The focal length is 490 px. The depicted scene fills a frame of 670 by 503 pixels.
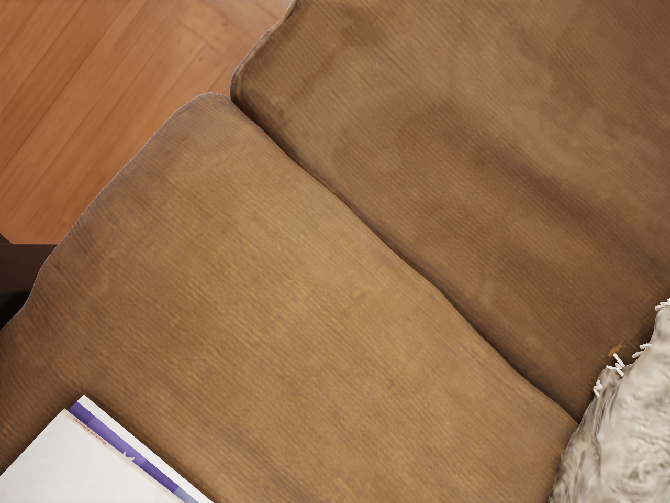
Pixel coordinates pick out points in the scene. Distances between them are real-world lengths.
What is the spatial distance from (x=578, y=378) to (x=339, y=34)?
315 millimetres

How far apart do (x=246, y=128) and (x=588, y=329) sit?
0.301 metres

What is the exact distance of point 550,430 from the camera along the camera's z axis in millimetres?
380

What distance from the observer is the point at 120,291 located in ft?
1.093

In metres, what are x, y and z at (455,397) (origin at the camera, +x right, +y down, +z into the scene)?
(0.090, 0.109, 0.365)

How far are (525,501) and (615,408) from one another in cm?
10.2

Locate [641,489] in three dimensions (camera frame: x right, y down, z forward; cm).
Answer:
(18.7, 14.5, 29.9)

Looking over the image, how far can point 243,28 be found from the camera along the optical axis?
814 mm

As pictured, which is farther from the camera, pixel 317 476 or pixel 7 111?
pixel 7 111

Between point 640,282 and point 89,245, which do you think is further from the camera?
point 640,282

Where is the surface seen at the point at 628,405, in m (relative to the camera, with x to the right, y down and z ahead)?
(0.196, 0.103, 0.326)

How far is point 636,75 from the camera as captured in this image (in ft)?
1.202

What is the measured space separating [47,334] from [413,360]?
25.6 centimetres

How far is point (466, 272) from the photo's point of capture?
36.6 cm

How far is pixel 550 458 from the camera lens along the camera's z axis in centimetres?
37.9

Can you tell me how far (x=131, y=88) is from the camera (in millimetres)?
809

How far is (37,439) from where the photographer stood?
0.299 meters

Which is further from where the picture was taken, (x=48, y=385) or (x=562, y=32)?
(x=562, y=32)

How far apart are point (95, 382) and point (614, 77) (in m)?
0.429

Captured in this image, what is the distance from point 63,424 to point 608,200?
0.398 m

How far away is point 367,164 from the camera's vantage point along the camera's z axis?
36.1 cm

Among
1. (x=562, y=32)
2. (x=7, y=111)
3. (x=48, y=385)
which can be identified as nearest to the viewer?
(x=48, y=385)

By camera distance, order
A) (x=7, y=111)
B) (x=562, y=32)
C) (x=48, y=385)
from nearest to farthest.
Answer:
(x=48, y=385), (x=562, y=32), (x=7, y=111)
